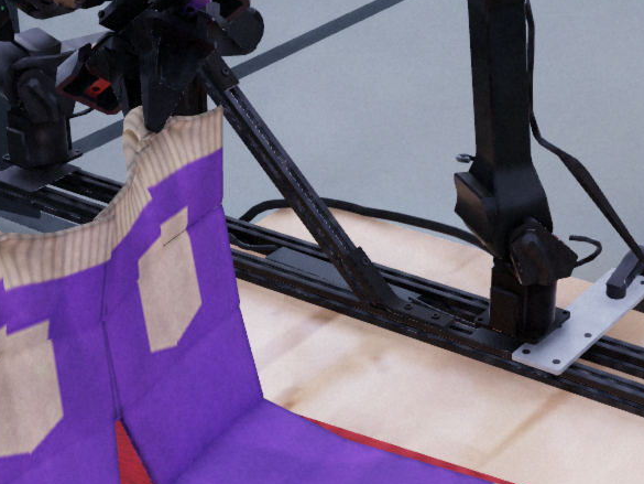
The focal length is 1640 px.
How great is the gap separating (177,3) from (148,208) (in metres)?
0.142

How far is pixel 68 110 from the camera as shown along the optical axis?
1.757 metres

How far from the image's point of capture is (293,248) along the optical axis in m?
1.637

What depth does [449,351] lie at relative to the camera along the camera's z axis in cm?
149.3

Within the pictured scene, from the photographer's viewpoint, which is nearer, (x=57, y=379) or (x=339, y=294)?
(x=57, y=379)

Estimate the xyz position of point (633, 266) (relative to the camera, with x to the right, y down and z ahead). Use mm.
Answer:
(290, 23, 1527)

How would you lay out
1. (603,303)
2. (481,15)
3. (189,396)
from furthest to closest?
(603,303) → (481,15) → (189,396)

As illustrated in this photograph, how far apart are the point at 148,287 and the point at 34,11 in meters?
0.662

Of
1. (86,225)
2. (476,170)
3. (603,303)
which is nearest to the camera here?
(86,225)

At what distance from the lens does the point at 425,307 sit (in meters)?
1.535

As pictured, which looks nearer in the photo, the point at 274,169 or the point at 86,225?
the point at 86,225

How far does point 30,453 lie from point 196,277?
194 mm

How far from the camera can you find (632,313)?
1.546 metres

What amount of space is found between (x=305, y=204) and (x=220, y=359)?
342 mm

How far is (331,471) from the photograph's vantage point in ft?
3.922

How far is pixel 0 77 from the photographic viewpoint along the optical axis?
1.718 m

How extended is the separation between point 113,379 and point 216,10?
80.1cm

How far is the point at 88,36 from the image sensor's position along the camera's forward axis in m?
1.798

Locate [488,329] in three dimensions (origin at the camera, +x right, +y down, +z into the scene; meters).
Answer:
(0.148, 0.077, 1.461)

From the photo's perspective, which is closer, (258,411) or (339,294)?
(258,411)

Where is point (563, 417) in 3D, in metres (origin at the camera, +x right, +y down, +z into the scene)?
(0.205, 0.149, 1.394)

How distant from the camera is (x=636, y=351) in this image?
1454mm

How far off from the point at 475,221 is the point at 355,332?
0.189 metres
